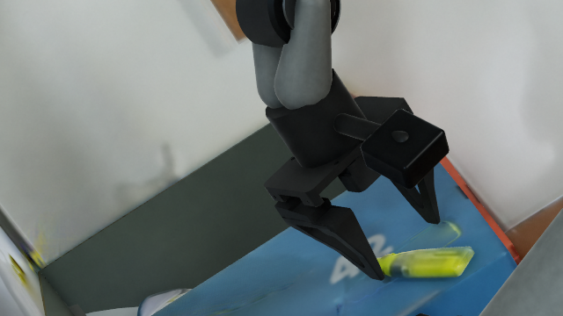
In camera coordinates, the yellow bottle @ (436,268) has a depth of 115.5 cm.
In camera coordinates, the spot at (376,223) has a depth of 126.6 cm.
In camera coordinates, the spot at (288,141) has a depth of 111.9 cm.
In camera coordinates, the spot at (321,296) has a depth of 122.2 cm.
